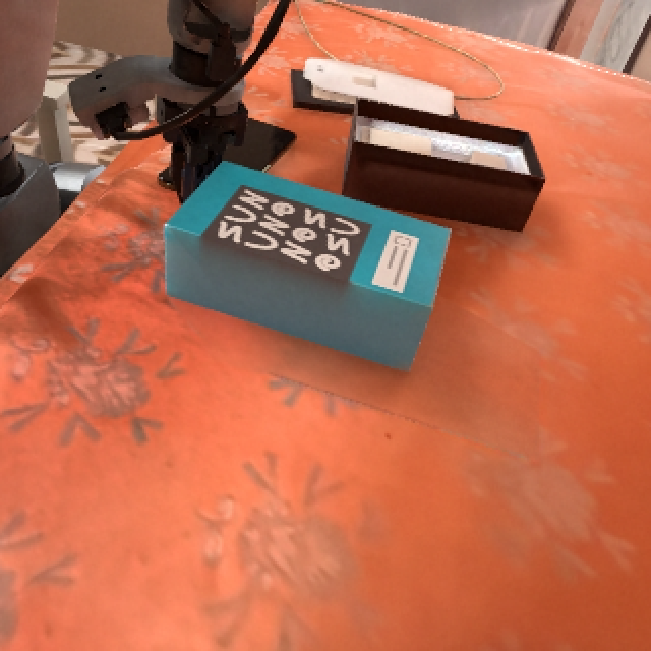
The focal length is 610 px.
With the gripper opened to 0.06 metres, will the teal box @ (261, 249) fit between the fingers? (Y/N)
N
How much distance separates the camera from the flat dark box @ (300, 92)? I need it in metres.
0.720 metres
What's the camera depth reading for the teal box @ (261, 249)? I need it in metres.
0.403 metres
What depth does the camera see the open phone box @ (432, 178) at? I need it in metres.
0.564 metres
